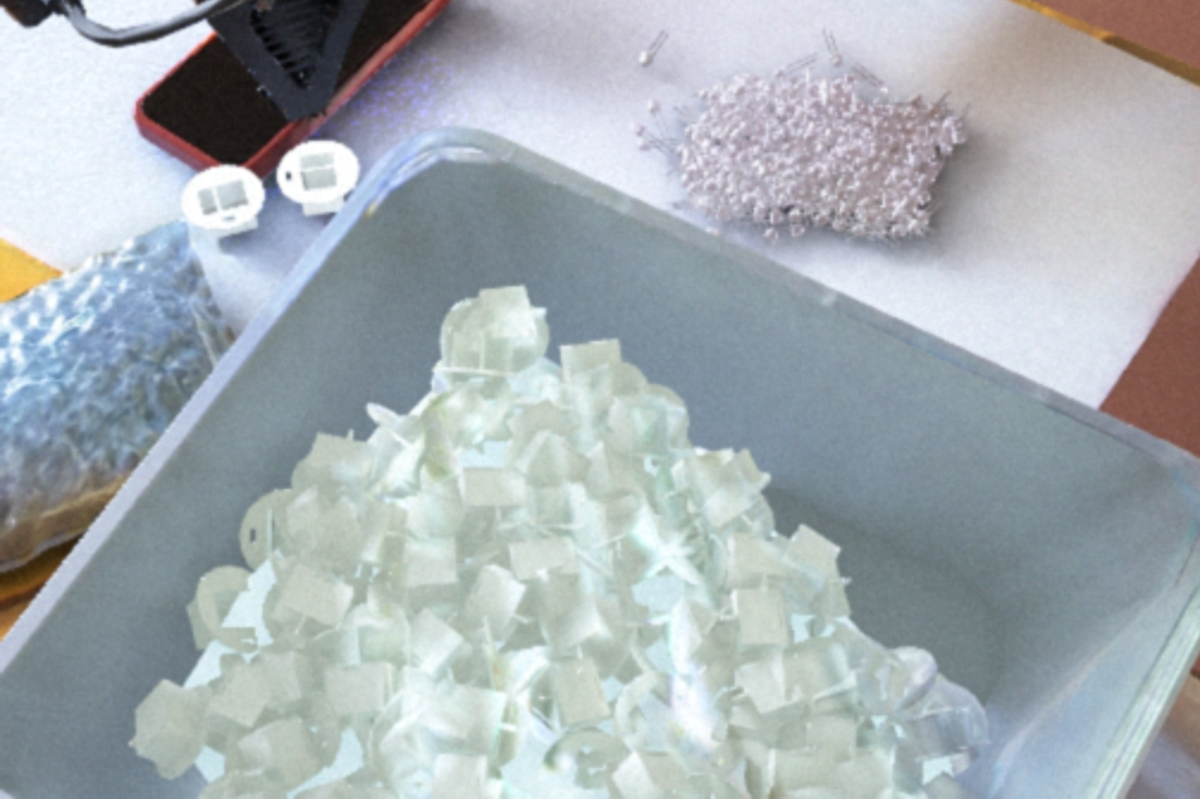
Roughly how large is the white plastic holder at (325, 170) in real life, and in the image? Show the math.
Actual size ≈ 3.2 cm
Opposite edges: (295, 200), (348, 147)
Size in the image = √((348 − 295)² + (200 − 147)²) = 75 px
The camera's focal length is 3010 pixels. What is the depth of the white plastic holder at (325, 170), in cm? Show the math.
Depth = focal length × actual size / size in the image = 3010 × 3.2 / 75 = 128.4 cm
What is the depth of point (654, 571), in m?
1.01
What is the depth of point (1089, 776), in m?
0.93
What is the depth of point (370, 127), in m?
1.25
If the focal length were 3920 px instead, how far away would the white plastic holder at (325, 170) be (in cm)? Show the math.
Depth = focal length × actual size / size in the image = 3920 × 3.2 / 75 = 167.3 cm
